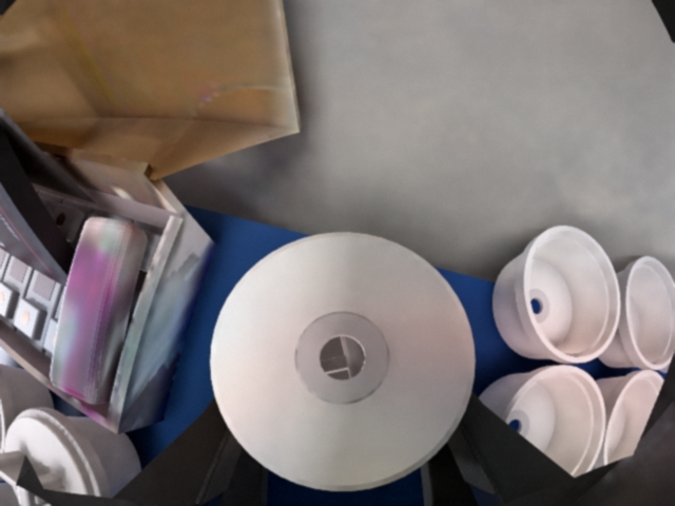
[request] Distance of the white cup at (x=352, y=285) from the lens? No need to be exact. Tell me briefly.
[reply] Somewhere near 2 inches.
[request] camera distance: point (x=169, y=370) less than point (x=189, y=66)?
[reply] No.
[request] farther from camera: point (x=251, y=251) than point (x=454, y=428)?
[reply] Yes.
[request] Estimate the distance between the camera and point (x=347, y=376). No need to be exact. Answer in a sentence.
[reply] It's 3 inches away.
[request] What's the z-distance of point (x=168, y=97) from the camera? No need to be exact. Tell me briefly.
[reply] Estimated at 3 inches.
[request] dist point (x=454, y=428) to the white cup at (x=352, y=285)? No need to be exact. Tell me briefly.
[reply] Estimated: 1 inch.
